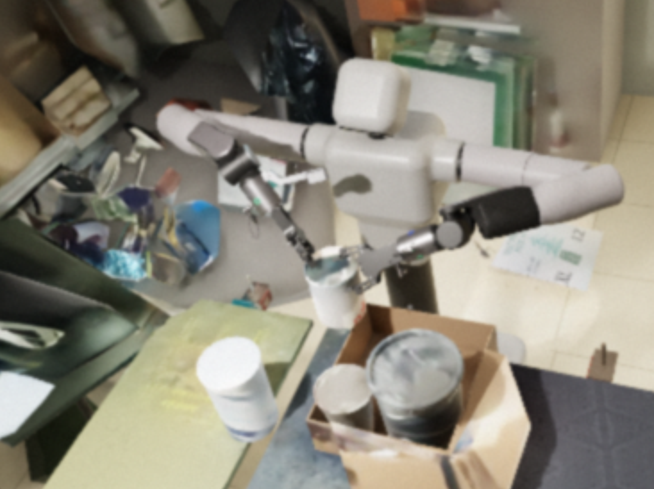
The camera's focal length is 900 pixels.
Q1. Would the white tub seen at (229, 384) be more than 3.4 m from the camera in this shot?
[A] Yes
[B] No
A1. B

Q2. how much further back is the printed white sheet seen at (563, 241) compared to the green board seen at (150, 466)
[A] 1.43 m
[B] 0.70 m
[C] 2.92 m
A2. A

Q3. For my depth test, please say which of the spot at pixel (413, 466) and the spot at pixel (161, 441) is the farther object.
[A] the spot at pixel (413, 466)
[B] the spot at pixel (161, 441)
A3. B

Q4. how far away is the spot at pixel (149, 406) from the camera in this shot
[A] 2.11 m
[B] 0.97 m
[C] 0.45 m
[D] 4.59 m
A4. A

Q5. Determine the distance from the white tub seen at (229, 384) to the printed white sheet seen at (563, 241).
[A] 9.05 m
[B] 4.20 m
[C] 1.95 m
A5. C

Q6. how far away is the spot at pixel (249, 131) from the camera in this shot
[A] 2.14 m
[B] 3.10 m
[C] 1.47 m
[D] 4.50 m
A6. A

Q7. Depth of the spot at pixel (419, 207) from the viewer?
[A] 3.50 m
[B] 2.05 m
[C] 1.20 m
[D] 0.70 m
A7. B

Q8. How far away from the viewer does the spot at pixel (376, 145) sit?
[A] 2.00 m
[B] 13.43 m
[C] 3.78 m
[D] 7.12 m
A8. A

